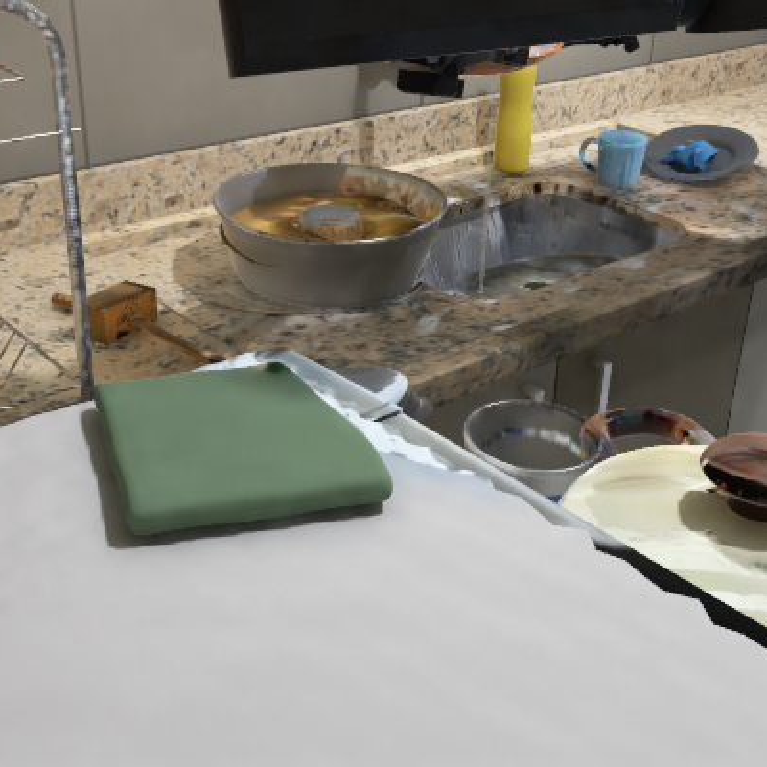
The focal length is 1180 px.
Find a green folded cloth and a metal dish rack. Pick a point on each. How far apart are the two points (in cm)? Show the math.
Green folded cloth: at (284, 461), depth: about 51.3 cm
Metal dish rack: at (73, 232), depth: about 90.7 cm
Difference in the image plane: about 26.2 cm
Depth difference = 90.7 - 51.3 = 39.4 cm
Total distance = sqrt(difference in the image plane^2 + depth difference^2) = sqrt(26.2^2 + 39.4^2) = 47.3 cm
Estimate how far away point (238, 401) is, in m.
0.556
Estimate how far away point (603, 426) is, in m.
0.772
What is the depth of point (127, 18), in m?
1.474
